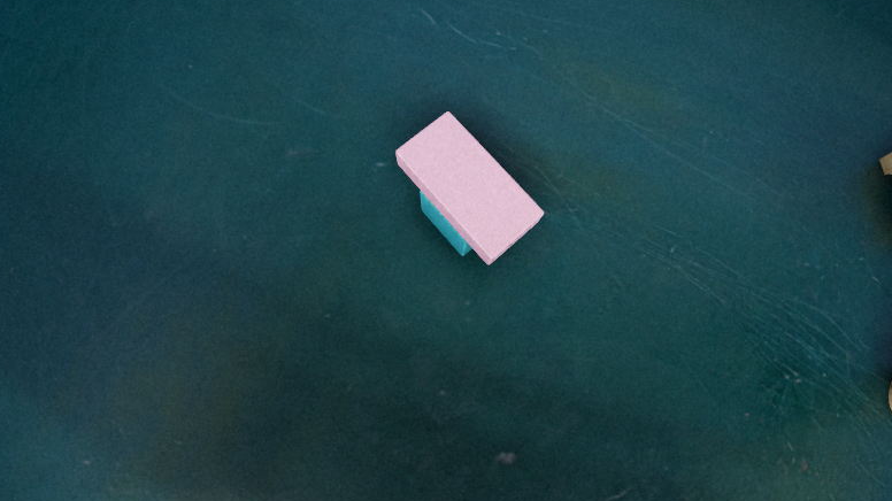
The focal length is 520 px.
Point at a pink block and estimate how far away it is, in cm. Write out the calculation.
Pixel: (466, 164)
Endpoints: (420, 132), (517, 239)
Size in pixels = √((517 − 420)² + (239 − 132)²) = 144 px
True size ≈ 5.8 cm
Depth = focal length × true size / size in pixels = 520 × 5.8 / 144 = 20.9 cm
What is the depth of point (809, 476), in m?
0.206
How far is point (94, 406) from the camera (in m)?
0.197
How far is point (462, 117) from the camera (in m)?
0.260
